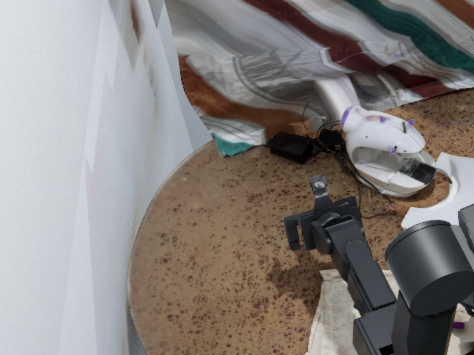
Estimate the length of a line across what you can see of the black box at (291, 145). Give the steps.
Actual size ≈ 9.1 cm
Edge pixels: (270, 139), (311, 152)
Size in the image = √((311 - 270)² + (152 - 139)²) = 43 px
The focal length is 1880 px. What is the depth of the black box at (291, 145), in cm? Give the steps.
Distance = focal length × actual size / size in the image = 1880 × 9.1 / 43 = 397.9 cm
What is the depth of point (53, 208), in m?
3.188
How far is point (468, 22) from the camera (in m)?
3.800
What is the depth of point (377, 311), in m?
3.310
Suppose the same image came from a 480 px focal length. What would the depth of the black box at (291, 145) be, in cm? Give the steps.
Distance = focal length × actual size / size in the image = 480 × 9.1 / 43 = 101.6 cm
